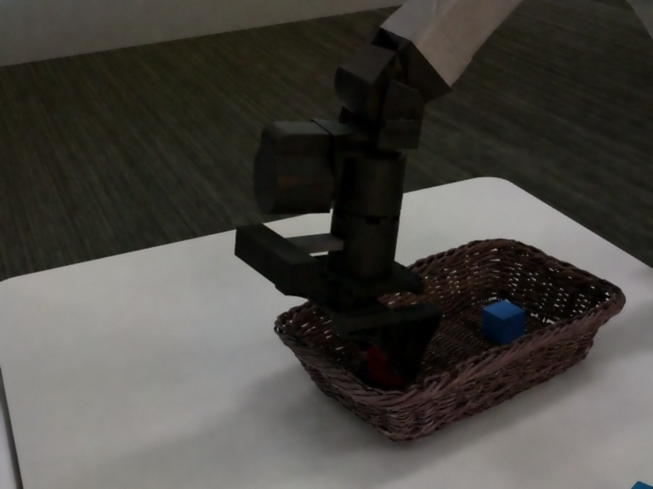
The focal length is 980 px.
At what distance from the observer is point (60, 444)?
0.864m

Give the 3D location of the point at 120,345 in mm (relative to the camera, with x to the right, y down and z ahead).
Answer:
(-213, 105, 1012)

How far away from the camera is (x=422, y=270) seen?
3.265 ft

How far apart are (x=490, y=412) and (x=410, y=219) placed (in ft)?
1.406

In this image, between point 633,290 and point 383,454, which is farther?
point 633,290

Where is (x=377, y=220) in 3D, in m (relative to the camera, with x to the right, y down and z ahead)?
(0.041, -0.020, 0.798)

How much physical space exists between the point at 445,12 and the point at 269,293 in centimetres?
44.8

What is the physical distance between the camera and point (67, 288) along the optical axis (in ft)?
3.733

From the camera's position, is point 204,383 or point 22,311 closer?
point 204,383

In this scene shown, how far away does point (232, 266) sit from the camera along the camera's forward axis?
1.165m

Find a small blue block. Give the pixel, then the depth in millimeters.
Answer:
(504,317), 927 millimeters

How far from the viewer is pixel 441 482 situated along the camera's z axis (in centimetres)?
78.8

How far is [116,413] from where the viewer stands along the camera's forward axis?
90.2 cm

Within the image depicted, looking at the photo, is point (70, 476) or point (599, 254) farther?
point (599, 254)

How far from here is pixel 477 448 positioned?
2.704 ft

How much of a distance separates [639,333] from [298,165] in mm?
426

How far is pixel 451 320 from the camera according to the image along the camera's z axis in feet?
3.268

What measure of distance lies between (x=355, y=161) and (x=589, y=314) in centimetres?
26.7
